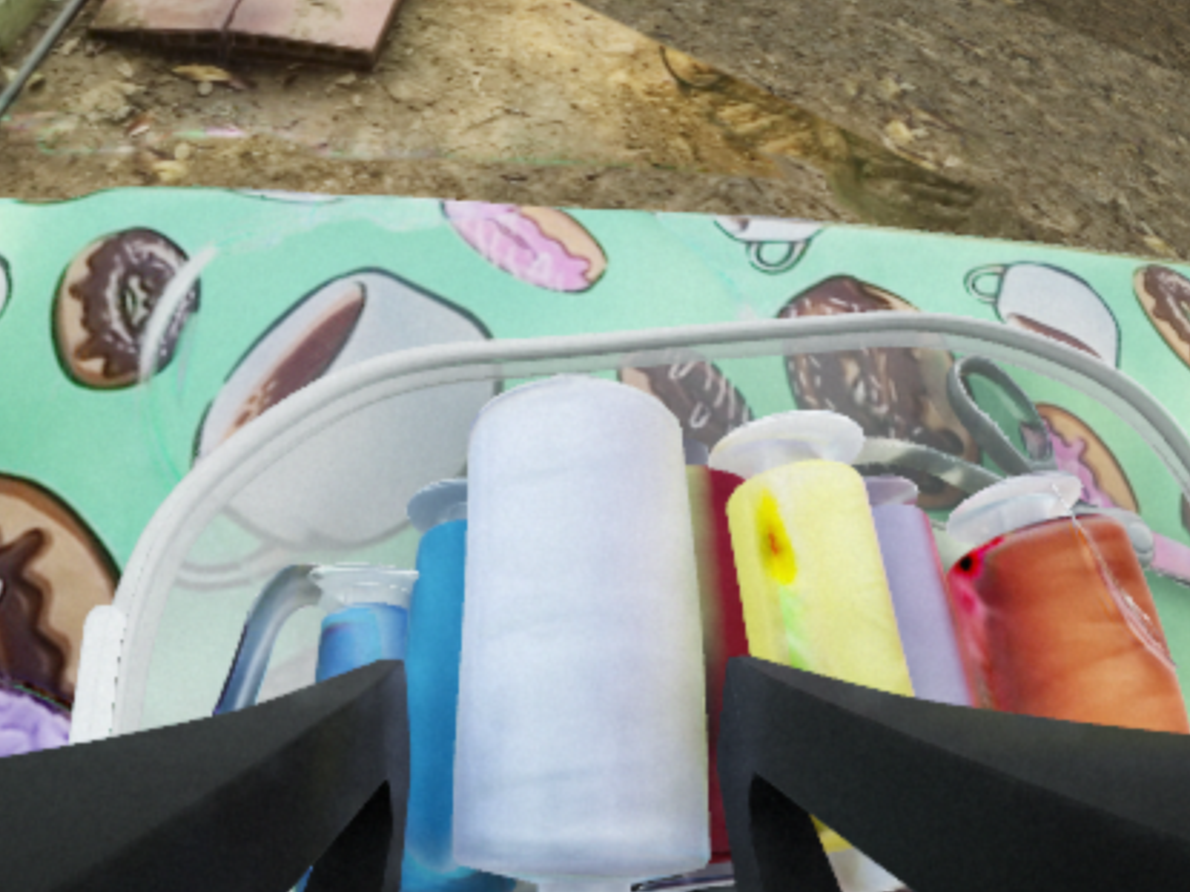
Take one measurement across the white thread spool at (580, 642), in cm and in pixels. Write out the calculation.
Actual size ≈ 2.8 cm
Opposite edges: (462, 642), (702, 642)
Apparent size = 702 - 462 = 240 px
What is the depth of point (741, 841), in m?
0.082
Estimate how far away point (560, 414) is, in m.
0.111
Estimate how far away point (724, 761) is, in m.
0.092
